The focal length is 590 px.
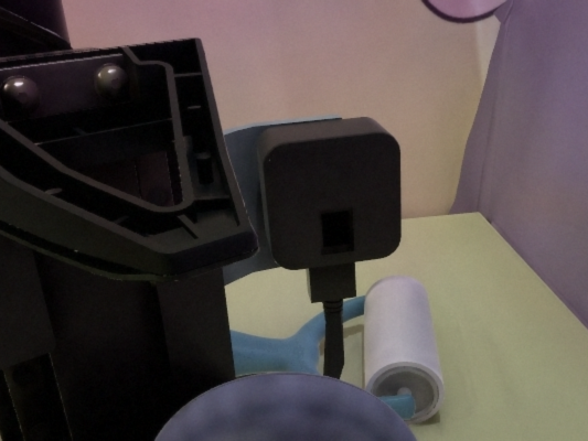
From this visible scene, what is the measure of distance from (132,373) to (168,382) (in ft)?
0.040

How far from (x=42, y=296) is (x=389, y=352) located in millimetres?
236

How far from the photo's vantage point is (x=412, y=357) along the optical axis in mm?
332

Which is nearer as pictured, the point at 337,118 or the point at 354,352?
the point at 337,118

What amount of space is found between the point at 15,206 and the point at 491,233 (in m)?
0.547

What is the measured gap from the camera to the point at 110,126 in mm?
133

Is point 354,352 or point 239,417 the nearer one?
point 239,417

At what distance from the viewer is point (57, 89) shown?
0.125 metres

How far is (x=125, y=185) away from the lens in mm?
152

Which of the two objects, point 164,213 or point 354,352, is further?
point 354,352

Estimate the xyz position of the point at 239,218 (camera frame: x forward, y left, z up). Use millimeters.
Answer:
(81, 7, 0)

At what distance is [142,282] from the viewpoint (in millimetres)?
163

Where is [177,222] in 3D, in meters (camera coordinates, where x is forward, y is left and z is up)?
(0.084, 0.017, 0.000)

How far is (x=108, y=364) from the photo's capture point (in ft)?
0.539

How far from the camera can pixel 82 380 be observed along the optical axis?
16.1cm

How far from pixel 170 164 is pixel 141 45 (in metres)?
0.045

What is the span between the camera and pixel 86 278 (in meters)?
0.153
